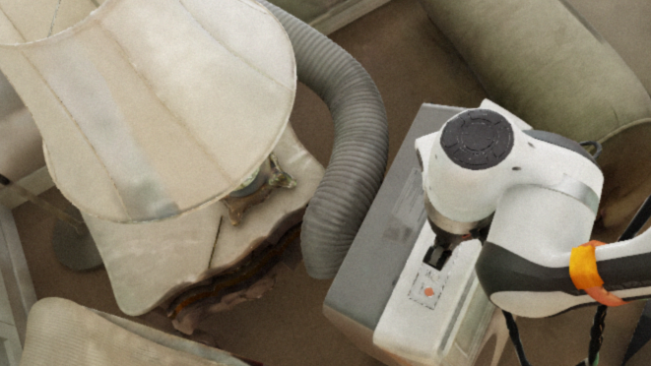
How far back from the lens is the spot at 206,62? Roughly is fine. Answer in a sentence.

The spot at 206,62 appears at a camera distance of 3 feet.

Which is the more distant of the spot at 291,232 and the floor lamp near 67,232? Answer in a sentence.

Depth comparison of the spot at 291,232 and the floor lamp near 67,232: the farther is the floor lamp near 67,232.

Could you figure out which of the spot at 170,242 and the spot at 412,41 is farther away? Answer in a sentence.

Of the spot at 170,242 and the spot at 412,41, the one with the larger depth is the spot at 412,41.

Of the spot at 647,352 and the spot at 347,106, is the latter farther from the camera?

yes

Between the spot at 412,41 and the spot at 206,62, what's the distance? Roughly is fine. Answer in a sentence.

The spot at 206,62 lies at a distance from the spot at 412,41 of about 5 feet.

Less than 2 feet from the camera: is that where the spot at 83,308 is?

no

